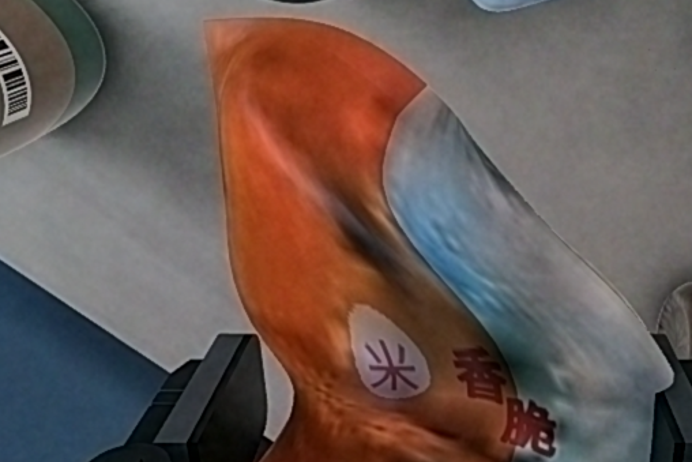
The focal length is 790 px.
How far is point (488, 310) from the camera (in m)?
0.12
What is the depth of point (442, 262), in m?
0.12
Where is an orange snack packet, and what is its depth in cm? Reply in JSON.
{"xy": [443, 299], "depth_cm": 12.5}
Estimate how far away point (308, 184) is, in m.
0.12
